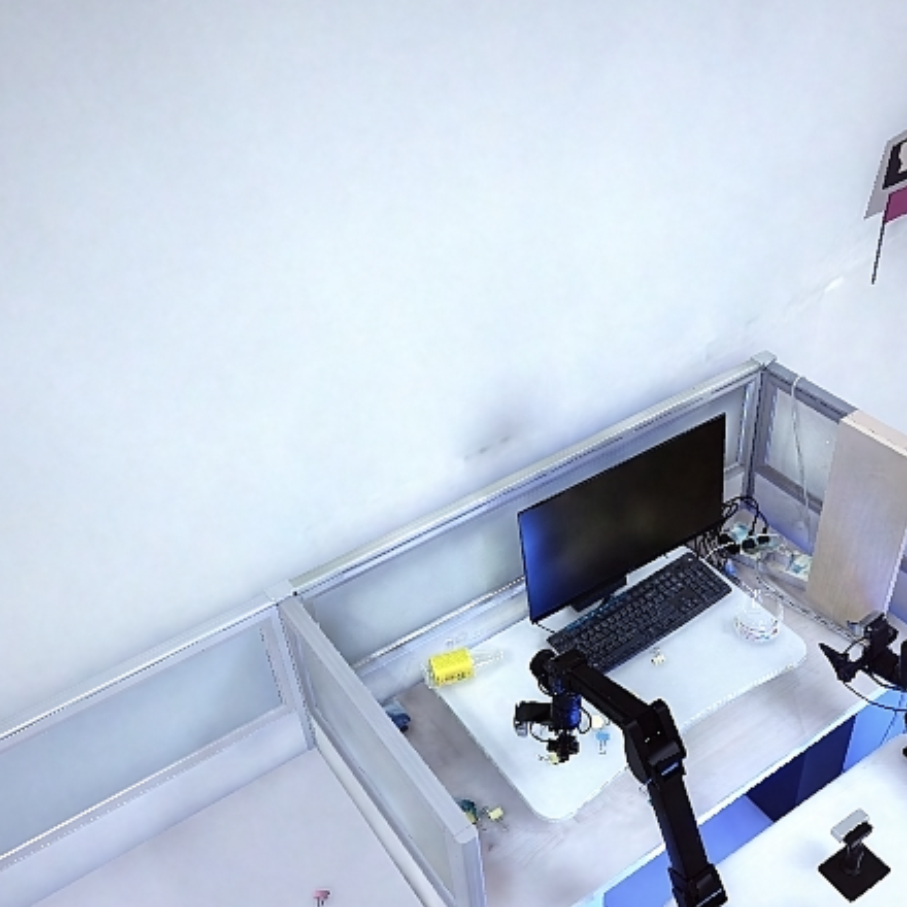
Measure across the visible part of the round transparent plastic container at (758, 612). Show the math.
Actual size ≈ 12.5 cm
Endpoints: (758, 590), (758, 643)
Apparent size = 643 - 590 = 53 px
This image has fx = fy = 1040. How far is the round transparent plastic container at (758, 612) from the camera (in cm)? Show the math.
Depth = focal length × actual size / apparent size = 1040 × 12.5 / 53 = 245.3 cm
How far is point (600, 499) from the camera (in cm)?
221.7
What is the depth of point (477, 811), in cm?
209.9
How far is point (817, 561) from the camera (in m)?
2.395
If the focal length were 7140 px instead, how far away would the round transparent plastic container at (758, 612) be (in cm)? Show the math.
Depth = focal length × actual size / apparent size = 7140 × 12.5 / 53 = 1684.0 cm
